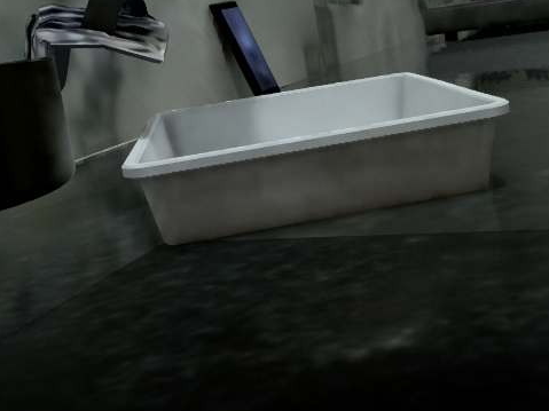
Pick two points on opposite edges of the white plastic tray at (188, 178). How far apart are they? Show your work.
Physical size ≈ 21.9 cm
Edges: (141, 183), (494, 120)
Apparent size = sqrt((494 - 141)^2 + (183 - 120)^2) = 359 px
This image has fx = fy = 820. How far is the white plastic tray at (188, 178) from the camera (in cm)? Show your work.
Depth = focal length * physical size / apparent size = 820 * 21.9 / 359 = 50.0 cm
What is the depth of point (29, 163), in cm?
25.7
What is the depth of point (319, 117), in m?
0.762
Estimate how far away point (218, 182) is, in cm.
49.1
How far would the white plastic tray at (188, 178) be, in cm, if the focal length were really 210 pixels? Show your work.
Depth = focal length * physical size / apparent size = 210 * 21.9 / 359 = 12.8 cm
